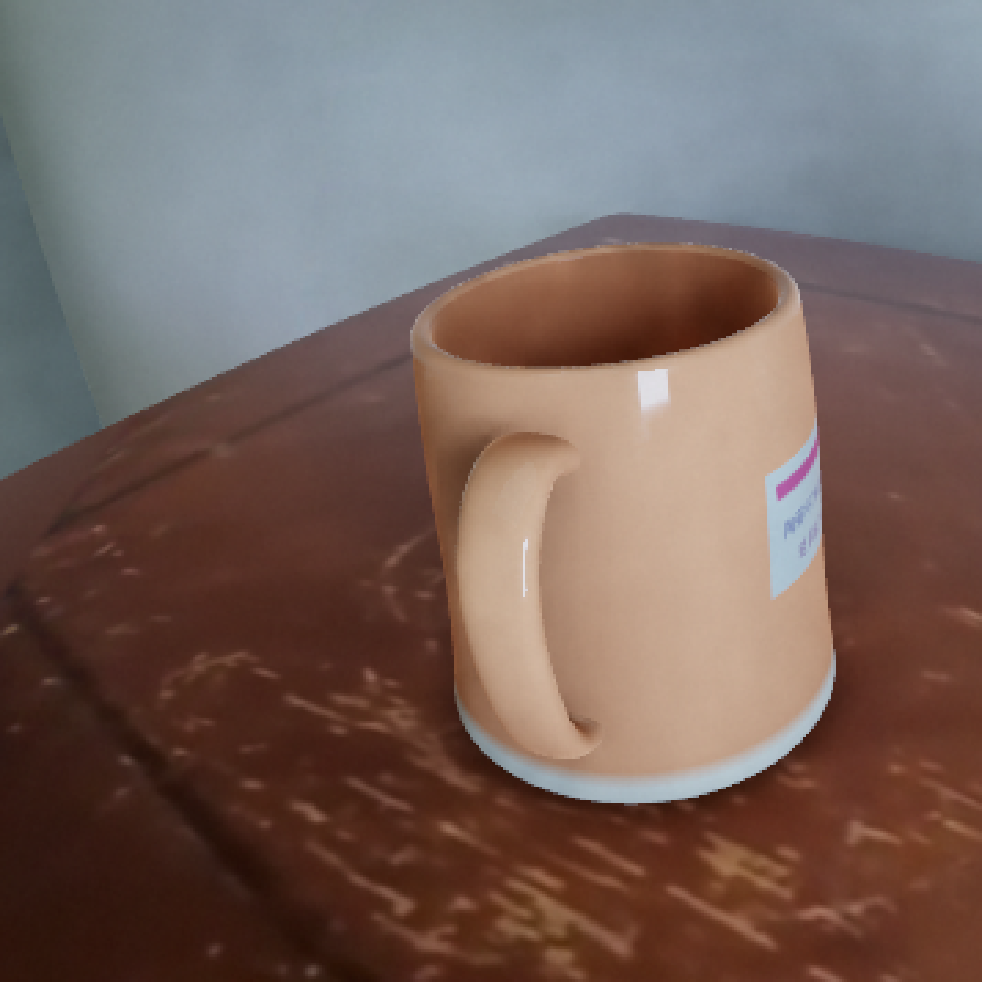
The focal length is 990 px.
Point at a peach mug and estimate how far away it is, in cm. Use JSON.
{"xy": [614, 378], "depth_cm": 16.7}
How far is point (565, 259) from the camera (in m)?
0.232
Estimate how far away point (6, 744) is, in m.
0.283
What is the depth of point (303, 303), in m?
1.105
